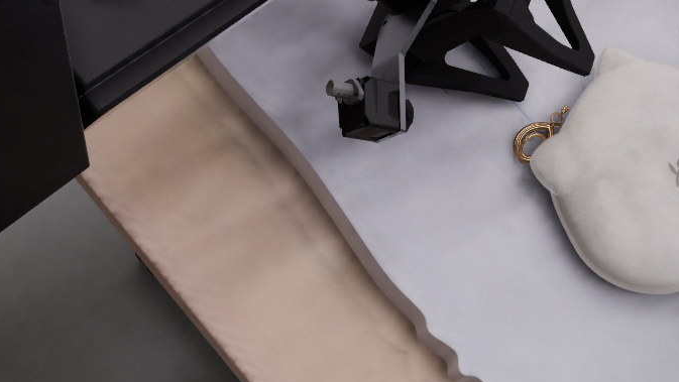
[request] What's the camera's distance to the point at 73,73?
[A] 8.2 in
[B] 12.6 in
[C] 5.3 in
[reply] B
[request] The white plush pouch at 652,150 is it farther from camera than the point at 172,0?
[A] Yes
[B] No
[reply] A
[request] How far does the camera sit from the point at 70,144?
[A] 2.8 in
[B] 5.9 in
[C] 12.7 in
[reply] C
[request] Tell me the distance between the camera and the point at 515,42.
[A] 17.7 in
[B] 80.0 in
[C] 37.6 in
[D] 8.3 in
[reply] A
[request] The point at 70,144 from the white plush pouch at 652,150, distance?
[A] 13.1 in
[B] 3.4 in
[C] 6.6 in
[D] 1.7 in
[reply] A
